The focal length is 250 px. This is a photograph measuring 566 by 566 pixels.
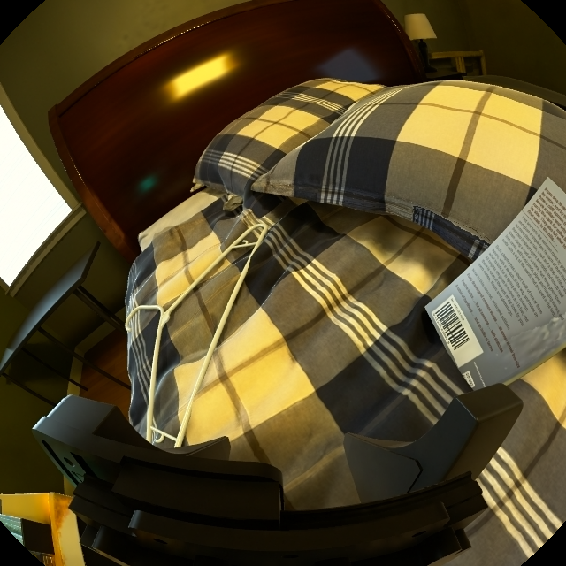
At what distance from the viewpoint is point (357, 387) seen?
8.81 inches

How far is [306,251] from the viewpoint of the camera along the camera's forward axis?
0.37 meters

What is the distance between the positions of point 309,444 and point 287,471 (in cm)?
3.3

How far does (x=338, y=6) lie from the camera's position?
0.66m

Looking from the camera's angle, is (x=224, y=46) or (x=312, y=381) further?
(x=224, y=46)

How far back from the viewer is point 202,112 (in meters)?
0.75

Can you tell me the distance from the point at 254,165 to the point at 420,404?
52.6cm

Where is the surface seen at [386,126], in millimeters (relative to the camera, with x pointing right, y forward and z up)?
(121, 243, 183)

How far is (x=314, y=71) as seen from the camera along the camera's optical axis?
778mm

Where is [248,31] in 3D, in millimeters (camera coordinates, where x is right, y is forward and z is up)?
(-138, 648, 994)

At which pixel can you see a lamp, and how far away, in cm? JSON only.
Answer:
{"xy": [414, 32], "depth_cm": 83.2}

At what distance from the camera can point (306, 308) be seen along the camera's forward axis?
0.30 m

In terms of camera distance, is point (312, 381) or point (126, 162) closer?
point (312, 381)

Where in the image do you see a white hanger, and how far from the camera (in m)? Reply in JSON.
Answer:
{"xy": [202, 372], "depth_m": 0.269}

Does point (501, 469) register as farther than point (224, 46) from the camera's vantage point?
No

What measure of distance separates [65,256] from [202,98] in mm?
1272

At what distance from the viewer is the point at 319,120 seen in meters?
0.54

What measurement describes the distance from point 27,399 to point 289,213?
1.81 meters

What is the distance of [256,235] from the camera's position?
0.45 metres
